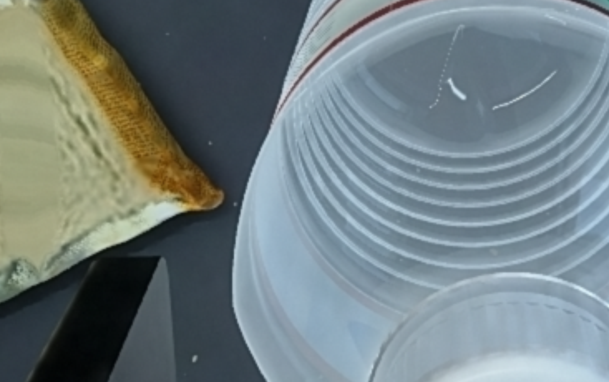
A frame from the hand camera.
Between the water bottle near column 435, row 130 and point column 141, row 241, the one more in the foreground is the water bottle near column 435, row 130.
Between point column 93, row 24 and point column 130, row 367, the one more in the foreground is point column 130, row 367.
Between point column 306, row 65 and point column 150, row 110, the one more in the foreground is point column 306, row 65.
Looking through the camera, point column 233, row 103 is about 31.2 cm away.
